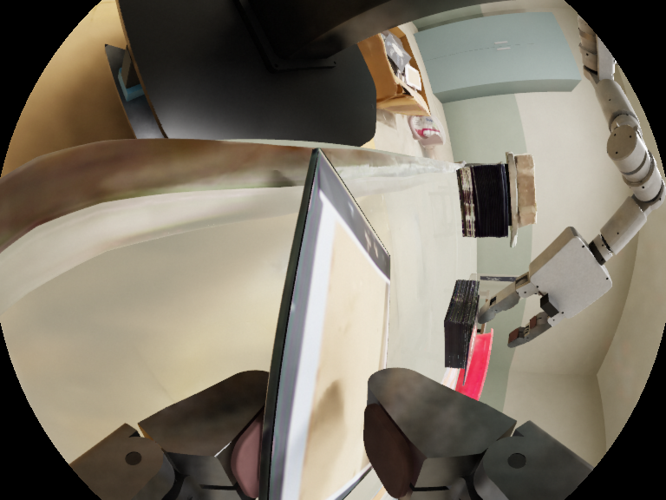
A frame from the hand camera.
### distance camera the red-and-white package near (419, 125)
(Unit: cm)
136.3

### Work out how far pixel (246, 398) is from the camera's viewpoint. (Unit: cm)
6.3

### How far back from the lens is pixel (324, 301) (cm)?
8.7

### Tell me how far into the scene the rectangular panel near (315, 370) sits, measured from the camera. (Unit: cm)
7.5

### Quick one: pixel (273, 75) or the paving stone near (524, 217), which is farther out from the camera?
paving stone near (524, 217)

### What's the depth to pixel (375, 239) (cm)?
15.6

